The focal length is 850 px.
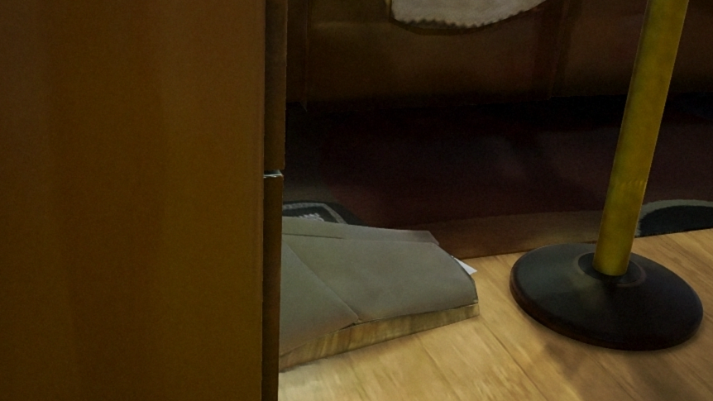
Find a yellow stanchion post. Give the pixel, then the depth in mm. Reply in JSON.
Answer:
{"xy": [591, 308], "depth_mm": 1525}

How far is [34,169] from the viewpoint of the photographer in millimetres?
494

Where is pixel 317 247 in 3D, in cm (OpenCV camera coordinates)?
(-7.1, 8.5, 153.2)

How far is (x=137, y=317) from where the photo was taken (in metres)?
0.558

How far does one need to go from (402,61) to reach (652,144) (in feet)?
2.260

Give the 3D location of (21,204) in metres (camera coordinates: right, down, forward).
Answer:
(-0.200, 0.002, 0.500)

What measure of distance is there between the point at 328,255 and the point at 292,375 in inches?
9.91

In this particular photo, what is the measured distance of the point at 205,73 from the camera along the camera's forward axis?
19.82 inches

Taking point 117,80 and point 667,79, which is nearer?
point 117,80

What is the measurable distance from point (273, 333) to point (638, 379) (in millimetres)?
978

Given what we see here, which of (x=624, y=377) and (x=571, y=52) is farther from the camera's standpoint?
(x=571, y=52)

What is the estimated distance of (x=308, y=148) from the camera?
221.8cm

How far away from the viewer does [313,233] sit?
62.09 inches

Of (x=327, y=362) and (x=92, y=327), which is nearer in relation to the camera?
(x=92, y=327)

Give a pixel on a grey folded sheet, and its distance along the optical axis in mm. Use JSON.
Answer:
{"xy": [391, 271], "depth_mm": 1530}

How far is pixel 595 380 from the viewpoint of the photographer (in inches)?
55.11

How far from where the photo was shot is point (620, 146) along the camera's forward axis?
4.924 ft

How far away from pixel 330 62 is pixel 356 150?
350 millimetres

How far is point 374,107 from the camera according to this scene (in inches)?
79.78
